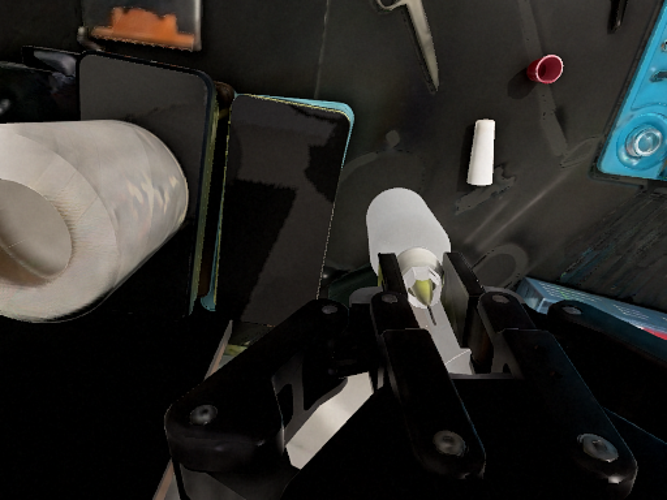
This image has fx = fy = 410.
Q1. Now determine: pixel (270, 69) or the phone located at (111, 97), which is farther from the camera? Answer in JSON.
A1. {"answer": "pixel (270, 69)"}

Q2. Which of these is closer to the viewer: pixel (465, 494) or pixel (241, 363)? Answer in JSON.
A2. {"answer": "pixel (465, 494)"}

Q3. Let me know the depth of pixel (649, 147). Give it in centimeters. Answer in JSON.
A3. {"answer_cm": 30}

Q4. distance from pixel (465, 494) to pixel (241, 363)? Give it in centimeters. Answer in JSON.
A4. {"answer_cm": 5}

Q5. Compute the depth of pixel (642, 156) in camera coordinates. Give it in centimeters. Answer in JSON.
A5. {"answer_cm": 30}

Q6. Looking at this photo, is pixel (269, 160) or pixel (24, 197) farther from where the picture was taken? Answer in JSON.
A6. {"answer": "pixel (269, 160)"}

